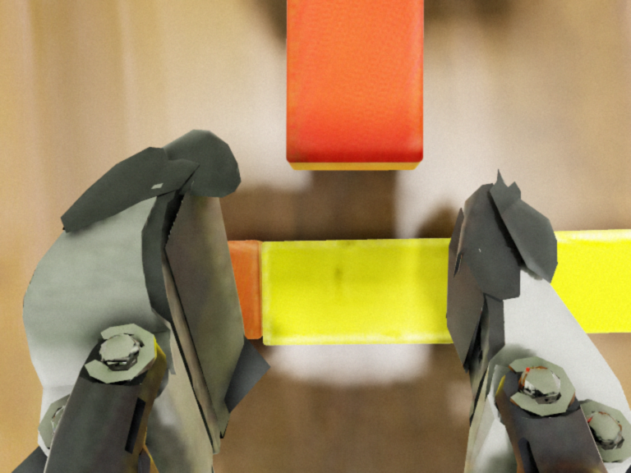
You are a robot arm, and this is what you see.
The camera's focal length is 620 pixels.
Query: How much farther than the spot at (98, 360) is the spot at (247, 452) from the camera (m)? A rough figure will do.
Result: 0.11 metres
Query: Can you measure the long yellow block seen at (414, 275) to the spot at (61, 432) (m)? A rough figure will do.
Result: 0.12 metres
Query: For the log: distance between the spot at (429, 124) and the spot at (458, 68) (m)? A rough figure will do.
Result: 0.02 metres
Query: Please verify whether the lens is less than 0.1 metres from the long yellow block seen at (414, 275).
Result: Nope
Query: Depth to the spot at (458, 68), please. In m, please. A rough figure will do.
Result: 0.19 metres
Query: For this image, determine the depth of the spot at (37, 117). In m, please. A rough figure will do.
Result: 0.19 metres
Query: Seen from the camera, which is farther off, the spot at (546, 409) or the spot at (429, 124)?
Result: The spot at (429, 124)
